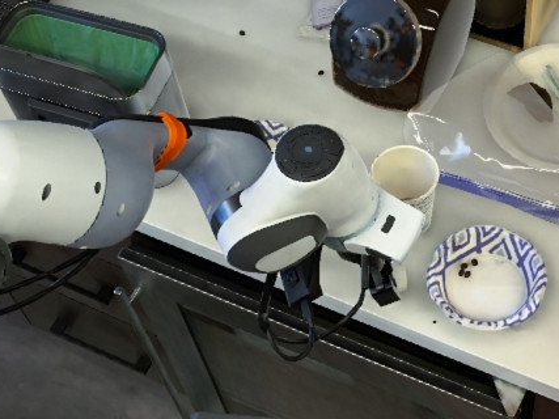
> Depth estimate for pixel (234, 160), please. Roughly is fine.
1.3 m.
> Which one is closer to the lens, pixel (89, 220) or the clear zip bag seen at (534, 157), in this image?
Pixel (89, 220).
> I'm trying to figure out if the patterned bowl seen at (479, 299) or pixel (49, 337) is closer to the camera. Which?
The patterned bowl seen at (479, 299).
